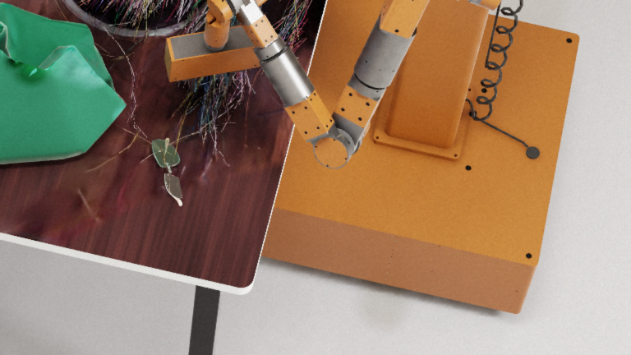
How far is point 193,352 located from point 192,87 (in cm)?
56.1

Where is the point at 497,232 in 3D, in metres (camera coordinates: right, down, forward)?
(0.355, 0.108, 4.878)

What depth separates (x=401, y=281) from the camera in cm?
500.6

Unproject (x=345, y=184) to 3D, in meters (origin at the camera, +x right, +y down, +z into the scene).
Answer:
(0.059, 0.014, 4.901)

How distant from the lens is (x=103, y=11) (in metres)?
4.479

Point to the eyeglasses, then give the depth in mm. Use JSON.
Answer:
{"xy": [166, 153], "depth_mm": 4335}

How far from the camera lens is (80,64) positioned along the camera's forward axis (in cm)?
414.5

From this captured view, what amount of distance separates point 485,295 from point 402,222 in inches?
9.96

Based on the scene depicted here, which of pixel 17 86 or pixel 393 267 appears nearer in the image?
pixel 17 86

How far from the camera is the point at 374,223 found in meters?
4.863

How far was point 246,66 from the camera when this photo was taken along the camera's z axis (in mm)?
4229

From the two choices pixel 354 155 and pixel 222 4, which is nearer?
pixel 222 4

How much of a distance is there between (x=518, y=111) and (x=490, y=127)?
0.240 feet

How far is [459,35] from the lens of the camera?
4.609 meters

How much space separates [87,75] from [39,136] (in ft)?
0.486

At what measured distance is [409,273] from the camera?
4.971 metres

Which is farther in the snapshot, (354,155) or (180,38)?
(354,155)

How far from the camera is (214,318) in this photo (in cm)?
445.5
